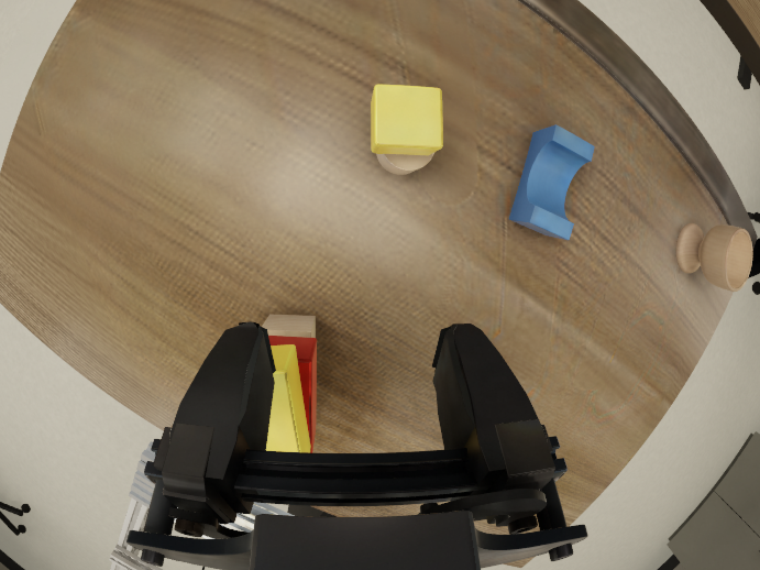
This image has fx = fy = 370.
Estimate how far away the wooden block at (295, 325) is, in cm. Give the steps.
Physical span: about 3.1 cm
Edge pixels: (262, 324), (315, 326)
Span in pixels = sqrt((315 - 262)^2 + (326 - 324)^2) = 53 px
Depth = focal length * physical span / span in pixels = 370 * 3.1 / 53 = 21.6 cm
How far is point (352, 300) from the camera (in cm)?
22.7
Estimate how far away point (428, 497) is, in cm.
7.4
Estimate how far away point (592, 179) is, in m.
0.208
